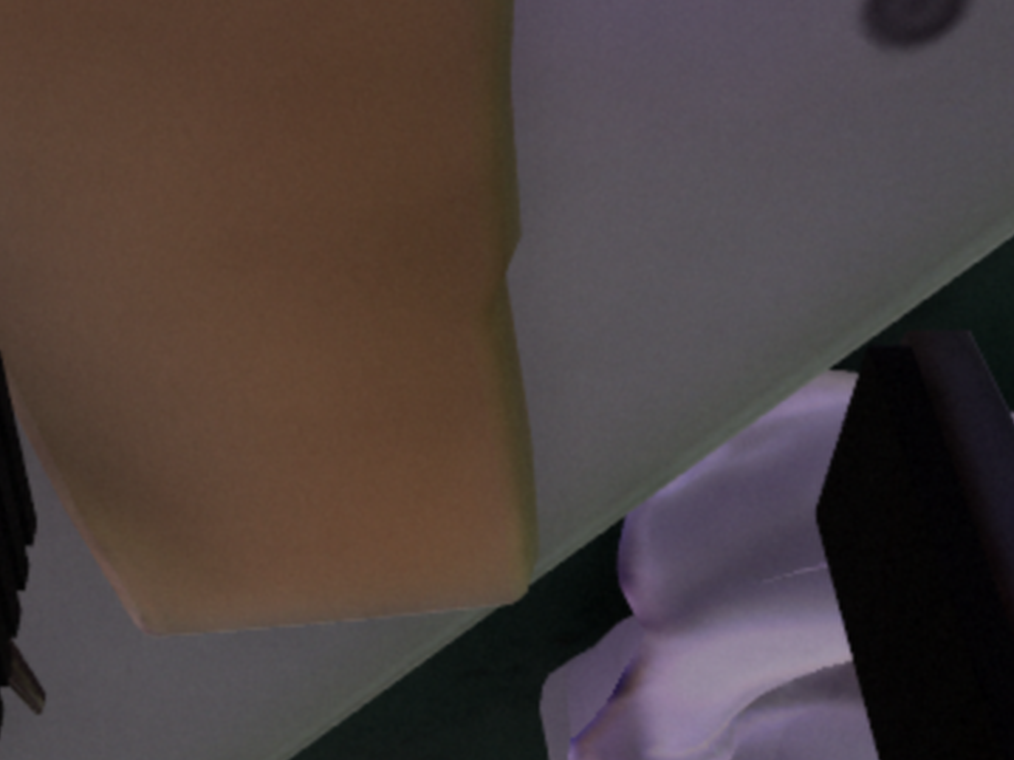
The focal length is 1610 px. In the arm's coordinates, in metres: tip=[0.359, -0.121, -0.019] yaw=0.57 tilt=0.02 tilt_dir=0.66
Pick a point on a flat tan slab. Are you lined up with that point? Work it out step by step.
Flat tan slab: pixel (224, 218)
Where the gripper would land: (414, 203)
Offset right in the picture ≈ -0.018 m
Offset up in the picture ≈ -0.002 m
Picture right, in the arm's axes = (cos(yaw), sin(yaw)) = (cos(0.57), sin(0.57)) = (0.842, 0.540)
Picture up, in the arm's axes = (-sin(yaw), cos(yaw)) = (-0.540, 0.842)
Move = offset right * picture right + offset up * picture up = -0.018 * (0.842, 0.540) + (-0.002) * (-0.540, 0.842) = (-0.014, -0.011) m
Target = tip + move = (0.359, -0.121) + (-0.014, -0.011) = (0.345, -0.132) m
Length of the move = sqrt((-0.014)^2 + (-0.011)^2) = 0.018 m
Lined up (within 0.02 m)? 0.018 < 0.02, so yes
